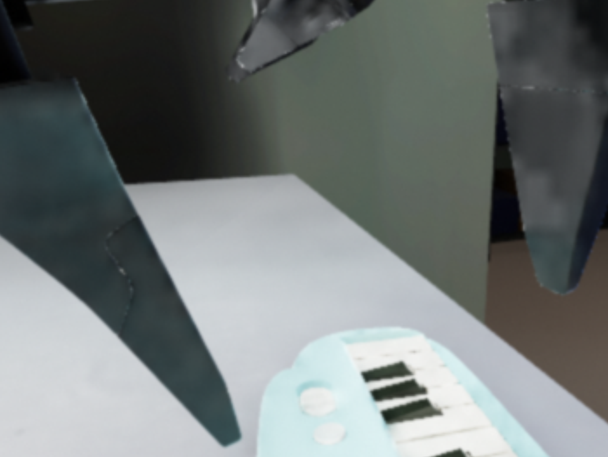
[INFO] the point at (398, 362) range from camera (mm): 226
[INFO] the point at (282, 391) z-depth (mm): 212
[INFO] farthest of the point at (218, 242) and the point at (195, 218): point at (195, 218)
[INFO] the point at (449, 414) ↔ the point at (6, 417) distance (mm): 181
